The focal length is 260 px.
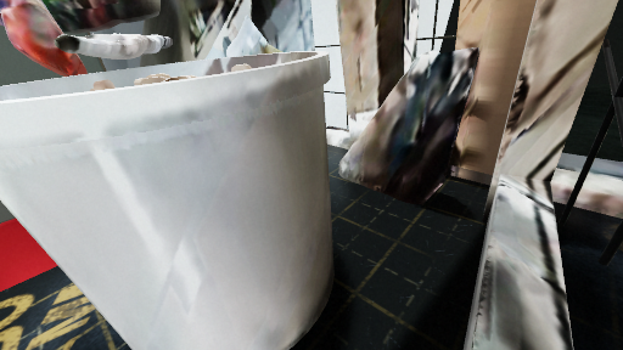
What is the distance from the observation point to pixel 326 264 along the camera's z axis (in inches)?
5.13

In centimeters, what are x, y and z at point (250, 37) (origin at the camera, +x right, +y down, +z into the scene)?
(-7.5, -16.9, 32.0)

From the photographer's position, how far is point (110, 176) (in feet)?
0.202

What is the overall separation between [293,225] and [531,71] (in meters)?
0.143

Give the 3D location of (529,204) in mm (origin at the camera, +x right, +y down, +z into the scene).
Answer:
(110, 15, 132)

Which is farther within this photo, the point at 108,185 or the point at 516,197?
the point at 516,197

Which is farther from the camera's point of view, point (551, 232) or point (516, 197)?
point (516, 197)

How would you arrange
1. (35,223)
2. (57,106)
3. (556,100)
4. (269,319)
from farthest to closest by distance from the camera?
1. (556,100)
2. (269,319)
3. (35,223)
4. (57,106)

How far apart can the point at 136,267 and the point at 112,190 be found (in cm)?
2.7

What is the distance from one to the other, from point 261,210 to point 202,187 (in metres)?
0.020

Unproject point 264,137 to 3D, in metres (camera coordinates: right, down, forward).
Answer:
(-0.013, -0.011, 0.075)

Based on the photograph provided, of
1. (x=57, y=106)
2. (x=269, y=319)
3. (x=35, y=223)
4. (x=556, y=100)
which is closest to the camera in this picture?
(x=57, y=106)

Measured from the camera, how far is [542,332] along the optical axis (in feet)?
0.260

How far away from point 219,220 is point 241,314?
0.142 ft

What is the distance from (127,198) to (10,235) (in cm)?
149.1

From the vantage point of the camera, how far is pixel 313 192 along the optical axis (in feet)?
0.334

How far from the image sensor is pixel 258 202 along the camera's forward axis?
0.081m

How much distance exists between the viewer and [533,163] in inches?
5.87

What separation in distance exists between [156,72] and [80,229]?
120 millimetres

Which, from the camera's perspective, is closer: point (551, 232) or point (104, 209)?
point (104, 209)

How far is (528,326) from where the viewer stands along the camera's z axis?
0.081 metres

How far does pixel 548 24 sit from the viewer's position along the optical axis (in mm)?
122

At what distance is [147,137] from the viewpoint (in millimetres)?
60
